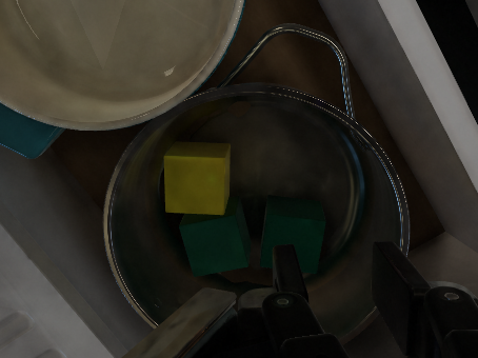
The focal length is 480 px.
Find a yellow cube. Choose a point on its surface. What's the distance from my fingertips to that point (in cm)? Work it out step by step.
Where the fingertips would meet: pixel (333, 264), depth ≈ 17.0 cm
Yellow cube: pixel (183, 187), depth ≈ 23.4 cm
Ahead = object depth − fingertip depth = 23.4 − 17.0 = 6.4 cm
Right of the fingertips ≈ -6.0 cm
Down from the fingertips ≈ -2.7 cm
Straight-line distance = √(ahead² + right² + down²) = √(6.4² + (-6.0)² + (-2.7)²) = 9.2 cm
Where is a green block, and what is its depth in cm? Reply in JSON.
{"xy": [213, 242], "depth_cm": 24.2}
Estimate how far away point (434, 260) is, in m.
0.254
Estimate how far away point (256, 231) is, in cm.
27.2
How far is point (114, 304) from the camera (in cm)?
23.0
